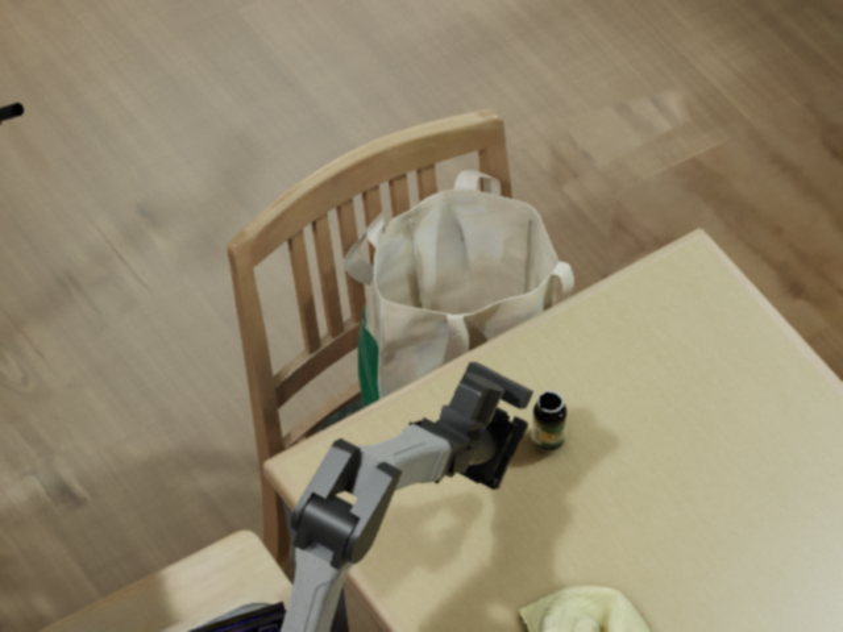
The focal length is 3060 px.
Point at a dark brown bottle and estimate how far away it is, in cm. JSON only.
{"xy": [542, 424], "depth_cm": 420.6}
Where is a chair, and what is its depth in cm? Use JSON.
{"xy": [448, 144], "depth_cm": 449.6}
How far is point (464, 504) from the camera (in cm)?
420.0
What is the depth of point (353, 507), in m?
3.691
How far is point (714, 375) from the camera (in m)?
4.334
